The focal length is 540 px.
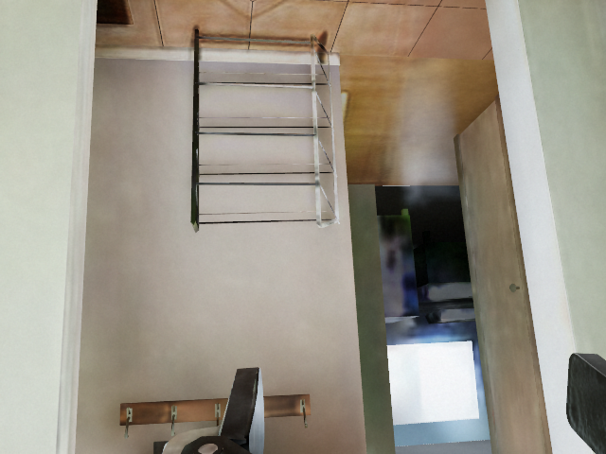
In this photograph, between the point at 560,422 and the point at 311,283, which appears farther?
the point at 311,283

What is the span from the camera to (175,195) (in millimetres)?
2069

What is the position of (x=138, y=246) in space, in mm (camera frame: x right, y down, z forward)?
(-610, 72, 2003)

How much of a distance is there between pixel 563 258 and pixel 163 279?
1.490 meters

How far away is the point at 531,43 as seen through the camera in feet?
2.955

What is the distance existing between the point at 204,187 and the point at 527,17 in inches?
55.89

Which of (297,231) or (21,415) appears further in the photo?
(297,231)

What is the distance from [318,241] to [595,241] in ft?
4.370

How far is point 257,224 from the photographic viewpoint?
6.839 feet

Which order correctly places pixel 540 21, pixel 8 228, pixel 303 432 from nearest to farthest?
pixel 8 228 → pixel 540 21 → pixel 303 432

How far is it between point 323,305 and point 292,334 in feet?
0.523

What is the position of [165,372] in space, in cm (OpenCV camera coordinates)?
(-48.8, 51.4, 190.8)

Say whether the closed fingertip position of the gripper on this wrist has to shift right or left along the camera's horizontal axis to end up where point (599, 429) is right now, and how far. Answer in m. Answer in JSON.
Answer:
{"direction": "right", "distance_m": 0.043}

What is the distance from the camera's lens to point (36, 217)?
28.40 inches

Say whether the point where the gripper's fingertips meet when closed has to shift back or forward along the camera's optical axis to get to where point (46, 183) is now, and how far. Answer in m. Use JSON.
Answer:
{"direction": "forward", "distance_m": 0.569}

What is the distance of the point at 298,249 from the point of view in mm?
2083

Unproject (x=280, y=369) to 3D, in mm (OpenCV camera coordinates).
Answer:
(-81, 519, 1965)

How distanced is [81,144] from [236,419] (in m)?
0.770

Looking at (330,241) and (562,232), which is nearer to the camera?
(562,232)

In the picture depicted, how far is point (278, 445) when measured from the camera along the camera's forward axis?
1901mm

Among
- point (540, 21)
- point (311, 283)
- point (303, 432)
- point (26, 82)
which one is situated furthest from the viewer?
point (311, 283)

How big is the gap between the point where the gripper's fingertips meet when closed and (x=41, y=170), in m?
0.703

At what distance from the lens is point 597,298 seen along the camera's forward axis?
806mm

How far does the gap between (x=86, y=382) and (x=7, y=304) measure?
130.8cm

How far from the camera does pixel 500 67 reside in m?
0.978

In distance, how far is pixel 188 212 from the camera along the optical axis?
2060 millimetres

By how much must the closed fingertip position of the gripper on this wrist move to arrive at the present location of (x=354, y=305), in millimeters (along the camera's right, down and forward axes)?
(166, 255, 1896)
